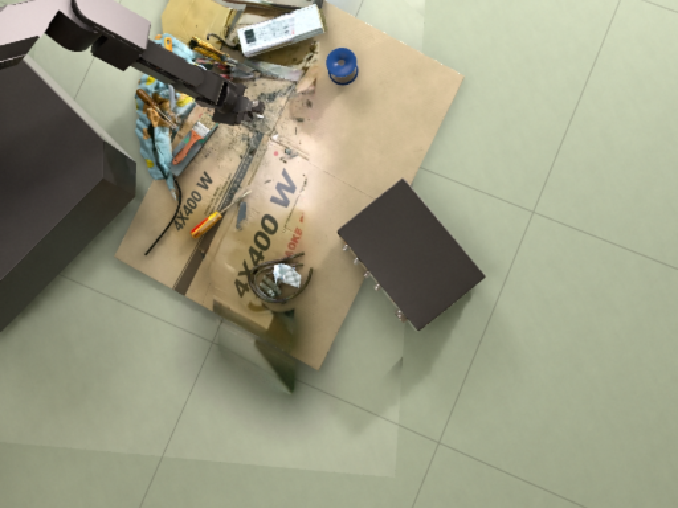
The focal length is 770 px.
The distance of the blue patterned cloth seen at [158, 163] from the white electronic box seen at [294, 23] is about 0.49 m.
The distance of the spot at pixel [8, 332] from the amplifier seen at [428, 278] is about 1.07 m.
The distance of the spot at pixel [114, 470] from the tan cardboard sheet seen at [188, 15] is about 1.16 m.
